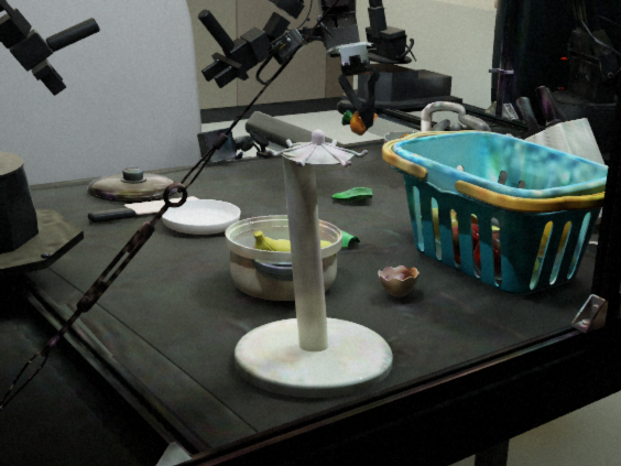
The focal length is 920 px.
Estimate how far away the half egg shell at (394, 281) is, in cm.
97.0
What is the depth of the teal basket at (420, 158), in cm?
104.3
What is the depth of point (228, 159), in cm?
141.9
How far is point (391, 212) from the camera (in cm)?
125.3
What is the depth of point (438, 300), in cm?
98.1
